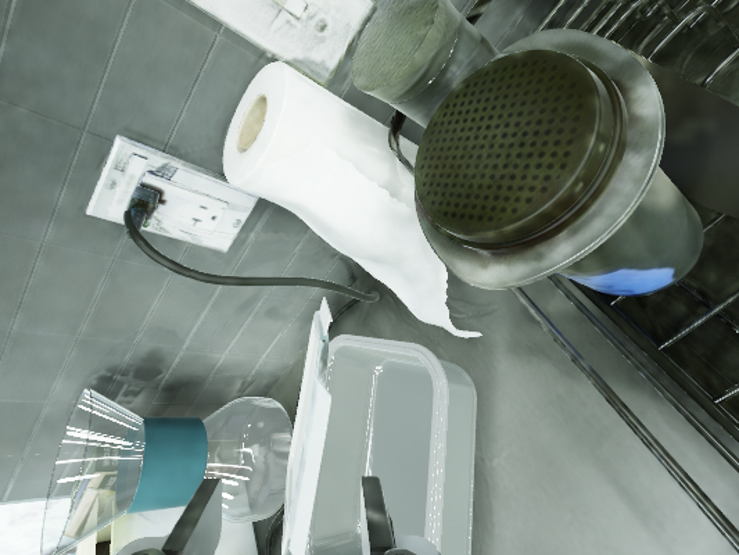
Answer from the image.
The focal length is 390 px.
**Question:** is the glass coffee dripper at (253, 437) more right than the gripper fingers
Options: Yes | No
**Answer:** No

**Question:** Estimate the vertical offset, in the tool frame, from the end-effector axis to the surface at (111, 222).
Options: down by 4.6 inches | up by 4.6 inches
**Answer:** up by 4.6 inches

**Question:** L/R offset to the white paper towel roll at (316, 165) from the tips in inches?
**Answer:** Right by 0.2 inches.

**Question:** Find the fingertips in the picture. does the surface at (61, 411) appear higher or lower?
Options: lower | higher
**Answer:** higher

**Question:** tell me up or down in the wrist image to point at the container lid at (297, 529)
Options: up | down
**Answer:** down

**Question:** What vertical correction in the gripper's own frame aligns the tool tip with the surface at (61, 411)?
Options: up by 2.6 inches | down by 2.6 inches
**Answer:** down by 2.6 inches

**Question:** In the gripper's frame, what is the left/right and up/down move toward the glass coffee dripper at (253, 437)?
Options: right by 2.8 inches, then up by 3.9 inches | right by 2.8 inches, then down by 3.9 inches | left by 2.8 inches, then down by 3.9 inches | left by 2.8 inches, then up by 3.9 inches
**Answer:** left by 2.8 inches, then down by 3.9 inches

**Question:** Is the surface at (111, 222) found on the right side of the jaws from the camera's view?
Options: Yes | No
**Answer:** No

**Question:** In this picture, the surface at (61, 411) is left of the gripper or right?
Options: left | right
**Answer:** left

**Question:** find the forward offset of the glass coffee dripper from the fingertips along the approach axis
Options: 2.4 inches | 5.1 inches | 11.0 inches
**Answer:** 11.0 inches

